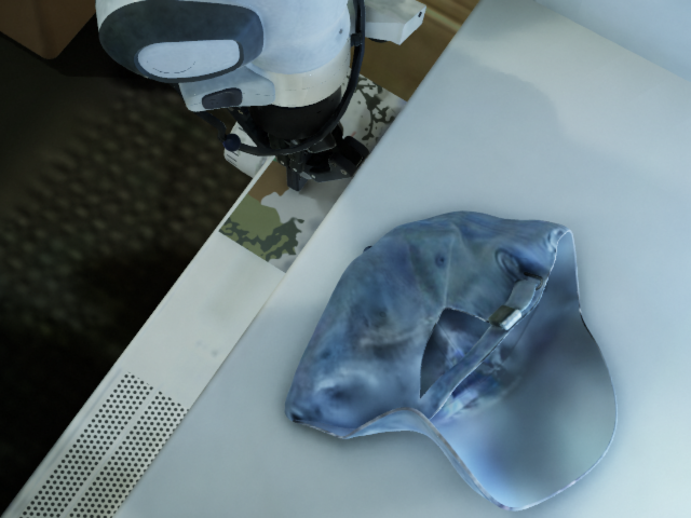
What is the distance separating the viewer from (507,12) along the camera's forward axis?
51.11 inches

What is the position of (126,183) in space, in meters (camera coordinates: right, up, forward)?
(-0.278, 0.095, 2.092)

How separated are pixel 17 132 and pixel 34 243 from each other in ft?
0.53

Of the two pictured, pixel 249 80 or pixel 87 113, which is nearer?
pixel 249 80

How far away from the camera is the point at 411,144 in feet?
4.08

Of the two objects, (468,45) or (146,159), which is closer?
(468,45)

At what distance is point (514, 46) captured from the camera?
128.5 centimetres

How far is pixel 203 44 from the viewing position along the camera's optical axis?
1.12 metres

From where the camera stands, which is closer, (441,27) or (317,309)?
(317,309)

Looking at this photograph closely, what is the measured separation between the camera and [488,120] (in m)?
1.26

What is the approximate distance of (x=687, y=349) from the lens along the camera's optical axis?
118.4 cm

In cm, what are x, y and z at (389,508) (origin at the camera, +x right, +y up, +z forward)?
(3.0, -17.0, 112.2)

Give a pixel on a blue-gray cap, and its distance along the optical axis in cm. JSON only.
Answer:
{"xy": [419, 337], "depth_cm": 114.8}

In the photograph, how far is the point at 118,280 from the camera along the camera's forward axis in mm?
2035

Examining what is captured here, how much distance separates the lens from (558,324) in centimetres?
117.6

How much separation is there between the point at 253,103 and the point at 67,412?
0.84m

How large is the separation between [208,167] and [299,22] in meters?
0.99

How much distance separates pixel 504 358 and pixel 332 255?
0.15 m
